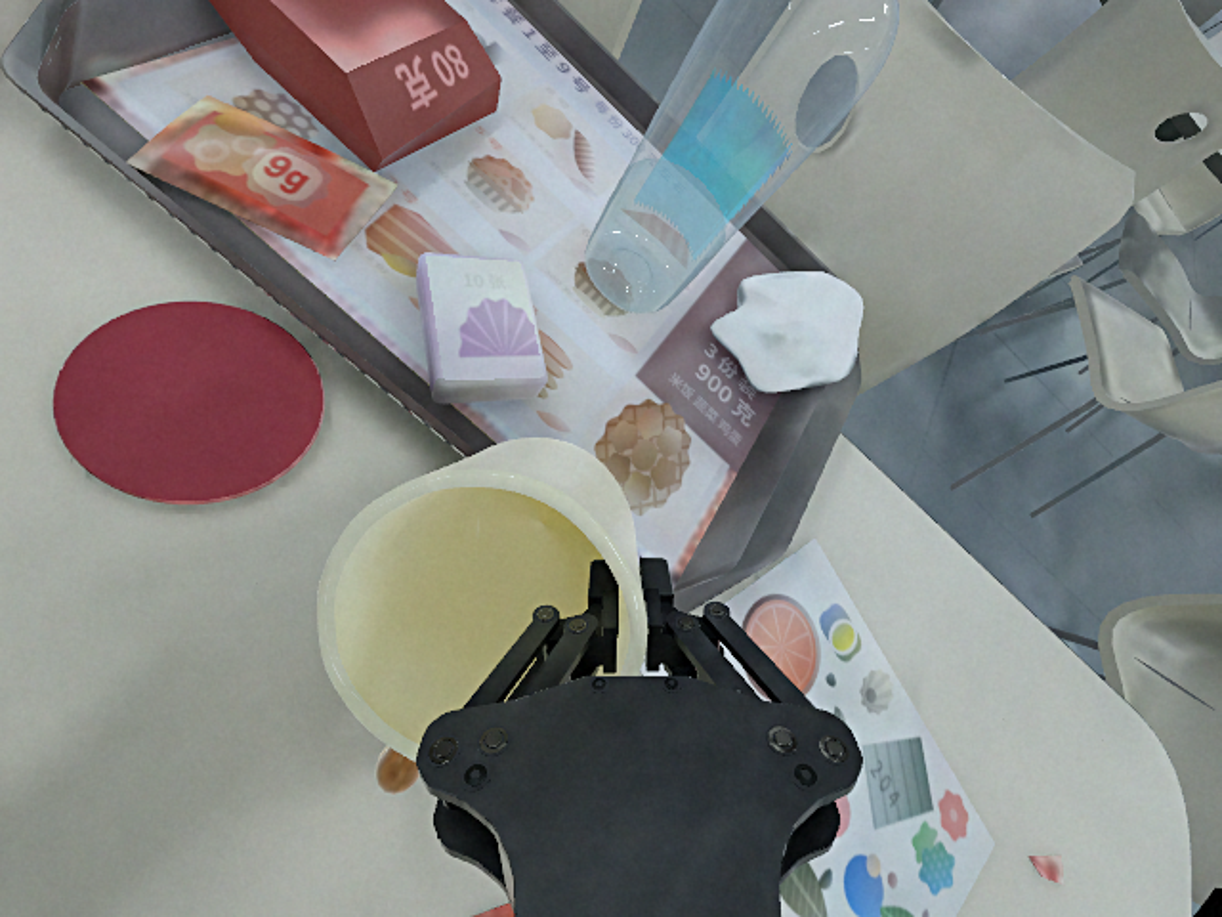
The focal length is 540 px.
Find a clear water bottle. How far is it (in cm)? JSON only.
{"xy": [804, 77], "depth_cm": 19.0}
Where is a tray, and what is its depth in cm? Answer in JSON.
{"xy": [44, 41], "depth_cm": 22.3}
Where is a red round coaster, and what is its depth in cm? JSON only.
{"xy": [184, 390], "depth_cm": 21.9}
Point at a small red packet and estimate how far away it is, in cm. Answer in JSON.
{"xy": [214, 165], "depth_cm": 24.4}
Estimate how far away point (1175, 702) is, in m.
1.031
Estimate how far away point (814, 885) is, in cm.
26.8
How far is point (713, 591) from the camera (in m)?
0.274
